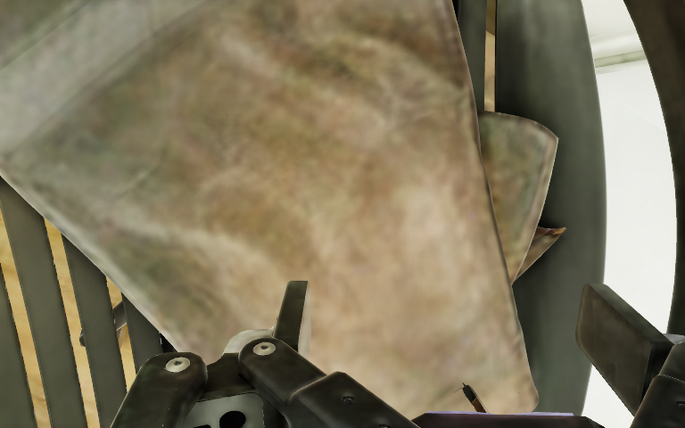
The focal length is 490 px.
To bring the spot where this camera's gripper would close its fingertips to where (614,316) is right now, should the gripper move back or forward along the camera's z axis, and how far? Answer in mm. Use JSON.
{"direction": "back", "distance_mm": 34}

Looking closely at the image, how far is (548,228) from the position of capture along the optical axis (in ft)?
1.05

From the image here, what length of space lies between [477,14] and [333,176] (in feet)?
0.45

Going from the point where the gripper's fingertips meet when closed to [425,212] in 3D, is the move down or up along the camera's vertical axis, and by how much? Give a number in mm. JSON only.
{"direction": "up", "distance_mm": 27}

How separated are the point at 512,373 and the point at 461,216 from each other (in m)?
0.07

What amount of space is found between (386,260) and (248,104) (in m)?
0.12

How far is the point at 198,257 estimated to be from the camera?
0.27 m

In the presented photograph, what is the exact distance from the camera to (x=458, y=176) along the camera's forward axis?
0.22 m

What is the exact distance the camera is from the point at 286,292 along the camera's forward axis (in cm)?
14.6

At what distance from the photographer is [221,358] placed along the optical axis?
118 mm

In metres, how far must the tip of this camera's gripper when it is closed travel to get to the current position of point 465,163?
0.07

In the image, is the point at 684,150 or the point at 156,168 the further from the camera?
the point at 156,168

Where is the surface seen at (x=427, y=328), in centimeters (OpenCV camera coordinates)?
(3.8, 5.1, 21.7)

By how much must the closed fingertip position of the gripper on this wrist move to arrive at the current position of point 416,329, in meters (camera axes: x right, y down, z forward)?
(0.001, 0.025, 0.049)

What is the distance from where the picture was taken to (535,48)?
0.30 metres

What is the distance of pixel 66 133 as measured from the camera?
261 millimetres

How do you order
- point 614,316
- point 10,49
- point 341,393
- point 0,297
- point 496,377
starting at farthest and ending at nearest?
point 0,297 → point 10,49 → point 496,377 → point 614,316 → point 341,393

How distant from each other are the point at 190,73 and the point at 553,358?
298mm

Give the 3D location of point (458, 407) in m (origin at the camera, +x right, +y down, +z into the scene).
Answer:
(0.051, 0.085, 0.214)

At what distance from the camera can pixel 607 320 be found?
13.9 centimetres

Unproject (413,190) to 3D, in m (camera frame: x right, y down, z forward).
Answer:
(0.033, -0.011, 0.230)

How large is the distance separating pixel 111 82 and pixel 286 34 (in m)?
0.10

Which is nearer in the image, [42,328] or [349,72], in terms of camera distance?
[349,72]

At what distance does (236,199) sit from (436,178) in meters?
0.11

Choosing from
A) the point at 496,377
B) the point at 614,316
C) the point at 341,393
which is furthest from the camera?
the point at 496,377

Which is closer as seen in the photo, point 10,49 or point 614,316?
point 614,316

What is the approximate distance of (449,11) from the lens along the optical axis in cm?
25.1
